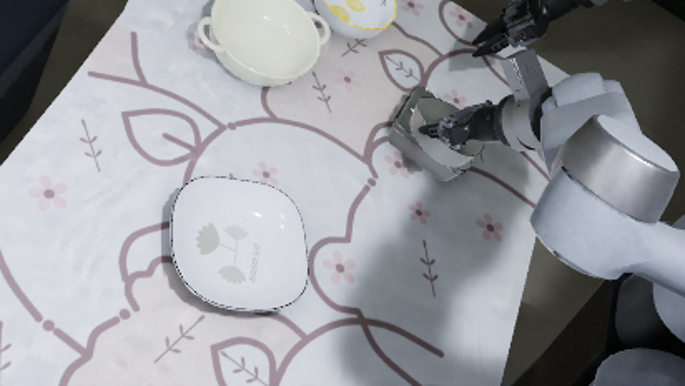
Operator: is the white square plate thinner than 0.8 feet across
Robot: Yep.
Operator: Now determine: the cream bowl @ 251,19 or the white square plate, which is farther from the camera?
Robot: The cream bowl.
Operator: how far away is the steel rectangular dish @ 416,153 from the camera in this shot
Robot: 4.9 feet.
